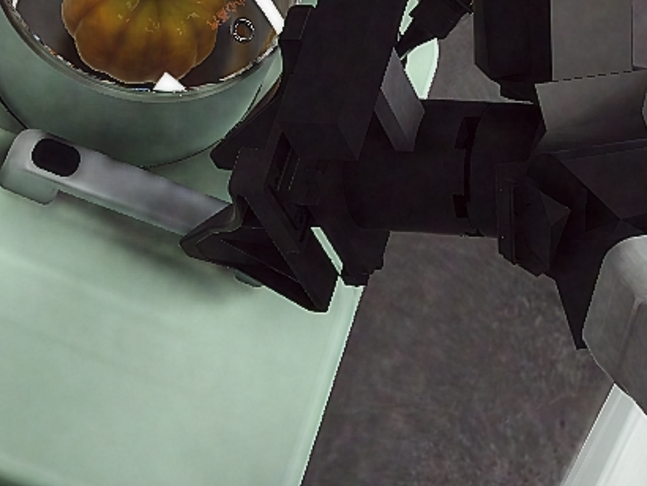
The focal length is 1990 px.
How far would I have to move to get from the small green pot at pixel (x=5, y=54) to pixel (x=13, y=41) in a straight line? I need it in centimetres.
2.3

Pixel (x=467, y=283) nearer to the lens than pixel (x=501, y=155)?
No

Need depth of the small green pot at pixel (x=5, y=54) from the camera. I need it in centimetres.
98.7

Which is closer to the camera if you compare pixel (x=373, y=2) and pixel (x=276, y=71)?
pixel (x=373, y=2)

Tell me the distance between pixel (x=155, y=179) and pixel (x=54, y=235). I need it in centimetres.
6.0

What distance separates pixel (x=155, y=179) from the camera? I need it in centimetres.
95.3

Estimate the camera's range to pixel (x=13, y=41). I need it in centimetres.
96.6

